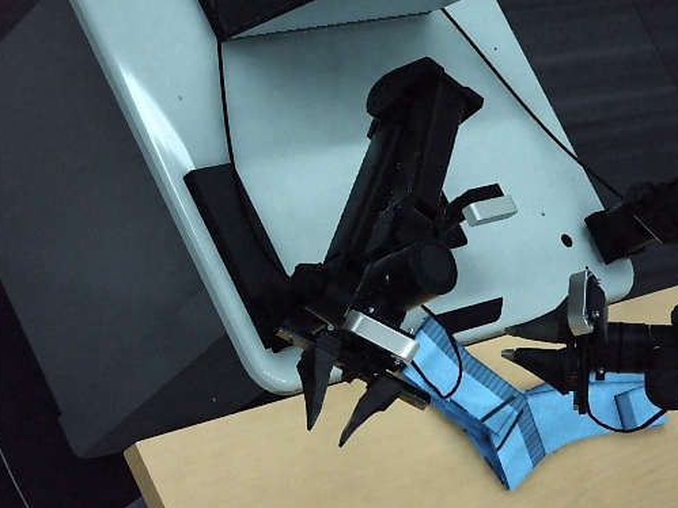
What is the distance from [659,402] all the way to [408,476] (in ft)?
0.988

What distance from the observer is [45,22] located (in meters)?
3.224

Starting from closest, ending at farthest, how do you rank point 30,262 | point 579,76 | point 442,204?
point 442,204, point 30,262, point 579,76

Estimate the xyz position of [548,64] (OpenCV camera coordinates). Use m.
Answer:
(0.384, -0.348, 4.543)

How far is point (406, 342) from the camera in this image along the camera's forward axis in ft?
8.057

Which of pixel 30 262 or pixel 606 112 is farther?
pixel 606 112

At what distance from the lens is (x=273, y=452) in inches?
105.67

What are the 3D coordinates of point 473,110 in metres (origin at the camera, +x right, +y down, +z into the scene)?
(0.151, -0.161, 2.782)

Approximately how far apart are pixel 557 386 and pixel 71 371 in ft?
2.625

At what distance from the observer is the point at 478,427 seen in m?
2.862

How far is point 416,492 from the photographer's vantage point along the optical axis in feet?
9.148

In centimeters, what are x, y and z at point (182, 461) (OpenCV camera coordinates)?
(-16.4, 21.7, 260.0)

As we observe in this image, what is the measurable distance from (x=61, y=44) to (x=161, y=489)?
2.766ft

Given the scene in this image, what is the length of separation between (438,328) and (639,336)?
10.51 inches

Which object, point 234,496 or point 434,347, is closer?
point 234,496

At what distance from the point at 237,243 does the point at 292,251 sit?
0.093 m

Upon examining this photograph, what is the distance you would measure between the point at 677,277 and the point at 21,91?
1604 mm

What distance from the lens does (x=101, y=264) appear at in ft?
10.581

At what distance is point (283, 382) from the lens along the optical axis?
2758 mm

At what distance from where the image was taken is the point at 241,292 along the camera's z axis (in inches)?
109.04

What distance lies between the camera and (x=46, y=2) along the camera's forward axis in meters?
3.215

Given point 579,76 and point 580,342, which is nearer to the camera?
point 580,342

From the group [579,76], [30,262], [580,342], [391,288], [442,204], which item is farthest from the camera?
[579,76]
